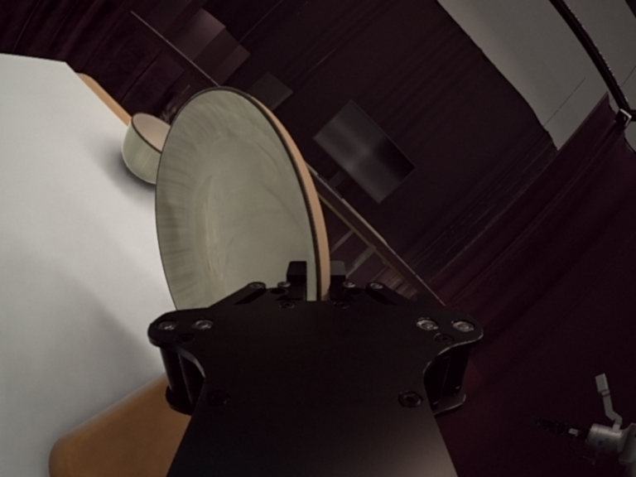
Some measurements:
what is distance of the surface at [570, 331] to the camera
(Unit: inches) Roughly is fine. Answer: 41 inches
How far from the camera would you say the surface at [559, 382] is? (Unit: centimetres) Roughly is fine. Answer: 94 centimetres
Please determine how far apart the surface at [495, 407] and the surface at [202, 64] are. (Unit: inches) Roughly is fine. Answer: 90 inches
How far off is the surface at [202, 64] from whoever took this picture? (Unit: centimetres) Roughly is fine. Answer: 162 centimetres
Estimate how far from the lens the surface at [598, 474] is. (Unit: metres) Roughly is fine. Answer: 0.56 metres
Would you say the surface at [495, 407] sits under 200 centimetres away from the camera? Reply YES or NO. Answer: YES
